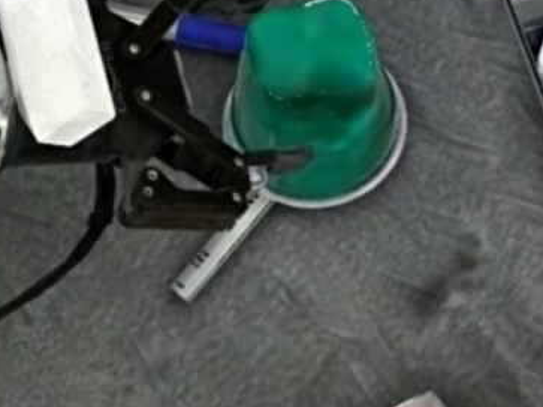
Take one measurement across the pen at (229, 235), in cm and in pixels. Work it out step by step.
Real size ≈ 7.2 cm
Edges: (178, 296), (263, 196)
Apparent size = √((263 − 178)² + (296 − 196)²) = 131 px
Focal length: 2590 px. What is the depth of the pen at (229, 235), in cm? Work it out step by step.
Depth = focal length × real size / apparent size = 2590 × 7.2 / 131 = 142.4 cm
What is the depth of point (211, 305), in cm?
144.2
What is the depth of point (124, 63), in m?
1.290
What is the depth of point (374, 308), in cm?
143.3
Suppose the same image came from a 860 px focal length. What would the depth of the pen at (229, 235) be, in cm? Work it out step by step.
Depth = focal length × real size / apparent size = 860 × 7.2 / 131 = 47.3 cm
